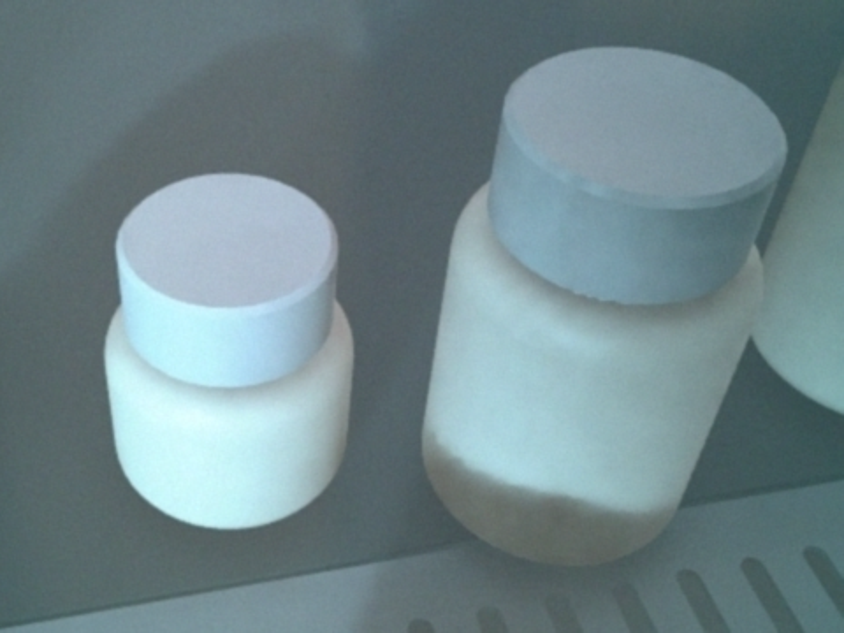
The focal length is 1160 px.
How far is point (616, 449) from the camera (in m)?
0.15
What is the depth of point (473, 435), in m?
0.17
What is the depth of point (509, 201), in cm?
14.5
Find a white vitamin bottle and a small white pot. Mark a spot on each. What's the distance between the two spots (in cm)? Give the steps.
White vitamin bottle: at (533, 392), depth ≈ 15.2 cm
Small white pot: at (255, 333), depth ≈ 15.3 cm
Difference across the image ≈ 3.7 cm
Depth difference = 15.3 − 15.2 = 0.1 cm
Total distance = √(difference across the image² + depth difference²) = √(3.7² + 0.1²) = 3.7 cm
